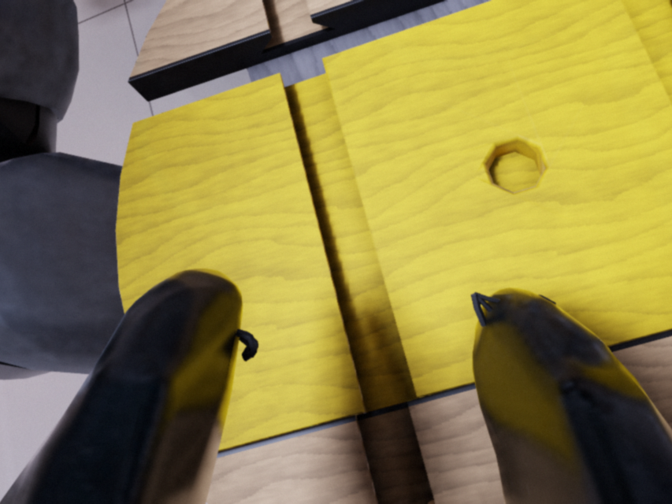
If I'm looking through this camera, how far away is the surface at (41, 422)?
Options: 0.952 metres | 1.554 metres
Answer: 0.952 metres
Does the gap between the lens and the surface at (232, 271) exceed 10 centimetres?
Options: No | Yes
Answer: Yes
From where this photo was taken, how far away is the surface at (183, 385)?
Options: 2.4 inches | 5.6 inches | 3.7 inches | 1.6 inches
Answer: 2.4 inches
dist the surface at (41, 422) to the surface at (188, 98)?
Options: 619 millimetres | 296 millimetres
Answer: 619 millimetres
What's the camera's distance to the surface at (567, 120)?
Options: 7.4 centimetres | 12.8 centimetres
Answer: 12.8 centimetres
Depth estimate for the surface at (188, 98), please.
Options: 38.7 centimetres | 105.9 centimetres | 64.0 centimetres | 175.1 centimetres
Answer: 105.9 centimetres
